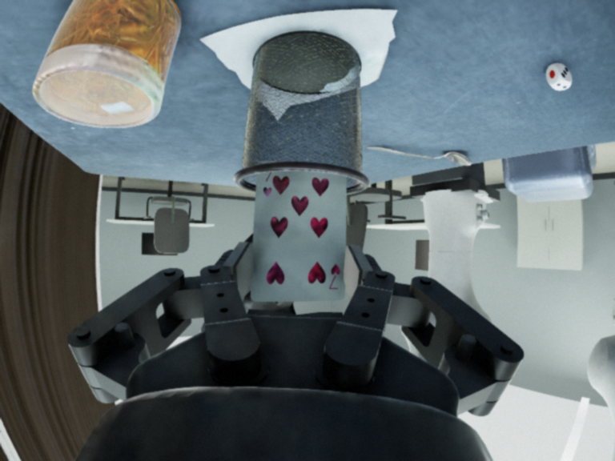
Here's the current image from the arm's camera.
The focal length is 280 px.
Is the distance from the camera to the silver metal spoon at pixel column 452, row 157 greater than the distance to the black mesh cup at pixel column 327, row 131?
yes
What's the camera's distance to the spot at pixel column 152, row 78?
approximately 10.9 centimetres
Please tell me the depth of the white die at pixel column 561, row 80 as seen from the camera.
approximately 12.0 centimetres
